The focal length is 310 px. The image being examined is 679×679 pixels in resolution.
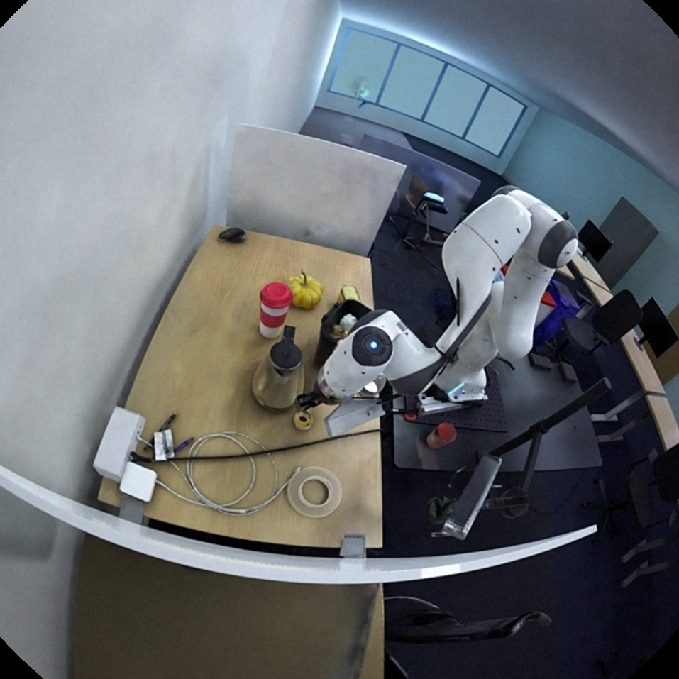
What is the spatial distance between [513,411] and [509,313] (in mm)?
646

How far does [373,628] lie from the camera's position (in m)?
0.534

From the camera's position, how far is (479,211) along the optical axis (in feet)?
1.562

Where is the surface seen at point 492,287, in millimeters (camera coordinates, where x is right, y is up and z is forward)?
(446, 148, 824)

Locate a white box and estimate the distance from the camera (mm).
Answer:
(118, 453), 578 mm

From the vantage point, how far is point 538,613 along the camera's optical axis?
1.263ft

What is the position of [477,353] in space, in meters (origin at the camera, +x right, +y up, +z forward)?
(0.405, -0.043, 0.854)

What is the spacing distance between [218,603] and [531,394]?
4.630 feet

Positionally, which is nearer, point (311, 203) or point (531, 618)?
point (531, 618)

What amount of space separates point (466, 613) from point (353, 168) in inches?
93.16

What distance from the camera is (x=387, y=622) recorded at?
2.137 ft

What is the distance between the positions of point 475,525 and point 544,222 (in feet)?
5.926

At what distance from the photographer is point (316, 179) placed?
120.5cm

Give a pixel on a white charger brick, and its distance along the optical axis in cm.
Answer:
(133, 478), 57.6 cm

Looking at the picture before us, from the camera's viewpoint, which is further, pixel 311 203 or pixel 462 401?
pixel 311 203

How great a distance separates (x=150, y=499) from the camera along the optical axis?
0.582 metres

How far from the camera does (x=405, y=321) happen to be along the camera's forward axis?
2.460m

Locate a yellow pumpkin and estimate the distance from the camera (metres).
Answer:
(305, 286), 1.087 metres

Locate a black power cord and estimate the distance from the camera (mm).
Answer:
(230, 456), 713 mm

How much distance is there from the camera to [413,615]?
0.647 meters

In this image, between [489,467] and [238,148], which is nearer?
[489,467]
